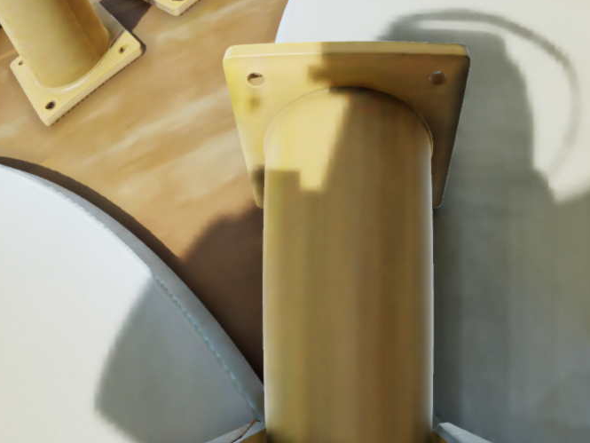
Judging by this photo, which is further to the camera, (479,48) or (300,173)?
(479,48)

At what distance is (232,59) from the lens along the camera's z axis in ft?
0.382

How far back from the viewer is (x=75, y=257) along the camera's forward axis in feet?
0.538

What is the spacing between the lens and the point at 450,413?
0.434 ft

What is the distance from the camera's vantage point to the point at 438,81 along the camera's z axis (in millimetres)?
118

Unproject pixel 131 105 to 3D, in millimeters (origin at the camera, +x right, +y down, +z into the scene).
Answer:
(-75, -52, 212)

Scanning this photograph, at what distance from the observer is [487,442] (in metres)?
0.082

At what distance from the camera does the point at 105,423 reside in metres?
0.140

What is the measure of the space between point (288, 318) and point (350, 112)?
52mm

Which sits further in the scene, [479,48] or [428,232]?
[479,48]

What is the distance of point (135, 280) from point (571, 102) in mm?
177

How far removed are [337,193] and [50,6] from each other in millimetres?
148

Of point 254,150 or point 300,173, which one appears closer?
point 300,173

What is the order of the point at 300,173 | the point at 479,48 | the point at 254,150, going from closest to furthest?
the point at 300,173, the point at 254,150, the point at 479,48

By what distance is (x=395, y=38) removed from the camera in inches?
7.57

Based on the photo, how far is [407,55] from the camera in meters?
0.111

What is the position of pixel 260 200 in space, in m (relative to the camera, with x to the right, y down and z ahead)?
(-0.011, -0.007, 0.161)

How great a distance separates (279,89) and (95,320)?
0.314 ft

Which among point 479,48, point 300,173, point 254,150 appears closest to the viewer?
point 300,173

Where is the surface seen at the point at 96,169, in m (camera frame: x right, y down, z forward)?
(-0.086, -0.023, 0.200)

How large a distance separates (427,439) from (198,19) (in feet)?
0.699

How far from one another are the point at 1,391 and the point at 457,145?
0.185 metres

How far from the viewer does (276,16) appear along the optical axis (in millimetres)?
226
